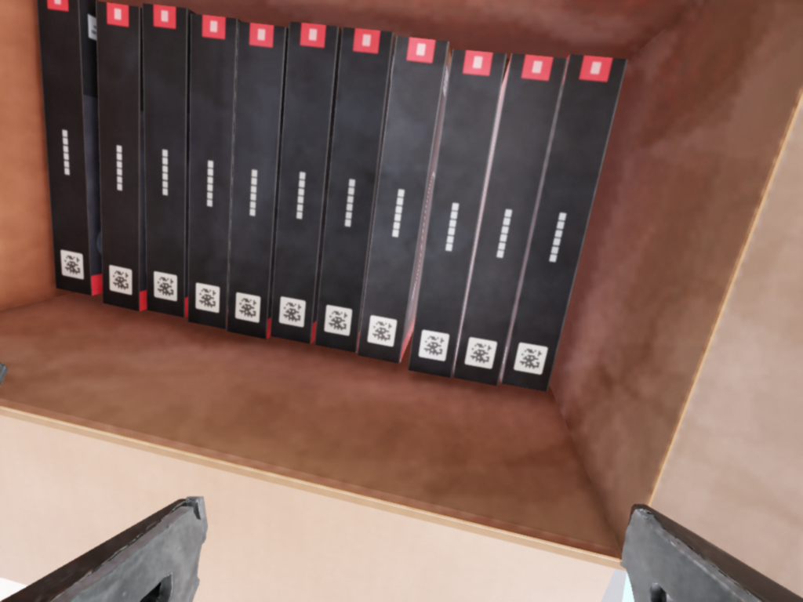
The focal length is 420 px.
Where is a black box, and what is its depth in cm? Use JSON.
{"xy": [205, 203], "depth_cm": 25.4}
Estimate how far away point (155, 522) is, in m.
0.08
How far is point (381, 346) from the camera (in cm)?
26.0
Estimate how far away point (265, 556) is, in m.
0.17
